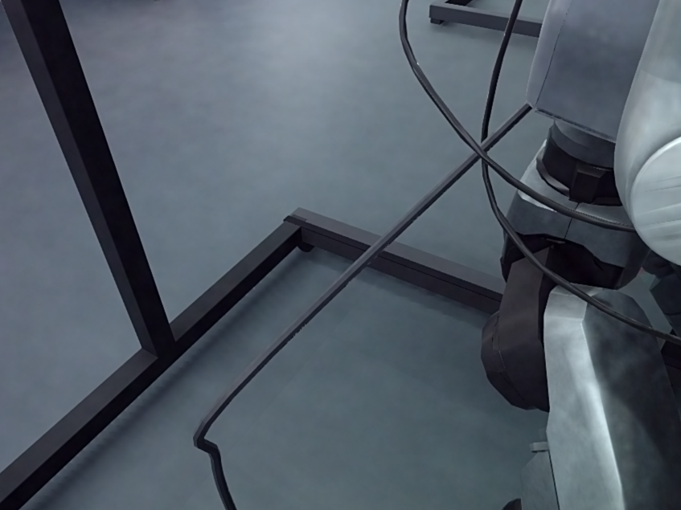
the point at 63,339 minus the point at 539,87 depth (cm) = 94.3
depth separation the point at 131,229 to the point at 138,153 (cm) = 97.0
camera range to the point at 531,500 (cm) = 41.2
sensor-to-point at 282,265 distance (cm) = 150.0
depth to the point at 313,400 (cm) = 118.8
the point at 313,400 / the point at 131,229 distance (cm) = 50.3
